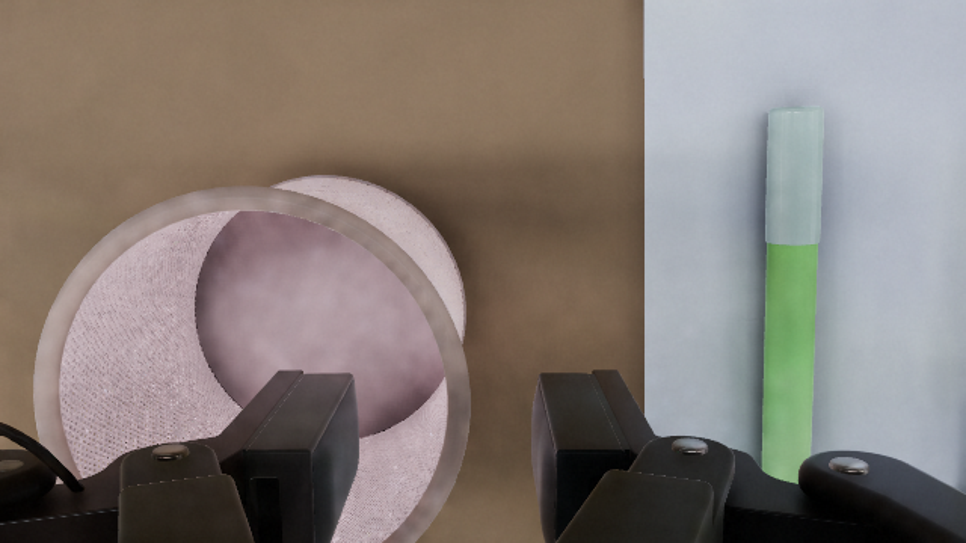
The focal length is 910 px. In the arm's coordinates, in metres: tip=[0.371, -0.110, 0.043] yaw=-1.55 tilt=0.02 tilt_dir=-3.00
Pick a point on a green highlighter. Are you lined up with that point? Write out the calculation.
Green highlighter: pixel (797, 337)
Where the gripper would land: (448, 408)
Offset right in the picture ~ 0.099 m
Offset up in the picture ~ -0.003 m
Picture right, in the arm's axes = (cos(yaw), sin(yaw)) = (cos(-1.55), sin(-1.55)) = (0.021, -1.000)
Picture up, in the arm's axes = (-sin(yaw), cos(yaw)) = (1.000, 0.021)
Move = offset right * picture right + offset up * picture up = 0.099 * (0.021, -1.000) + (-0.003) * (1.000, 0.021) = (-0.001, -0.099) m
Target = tip + move = (0.371, -0.110) + (-0.001, -0.099) = (0.370, -0.209) m
Distance to move = sqrt((-0.001)**2 + (-0.099)**2) = 0.099 m
Lined up (within 0.02 m)? 0.099 >= 0.02, so no
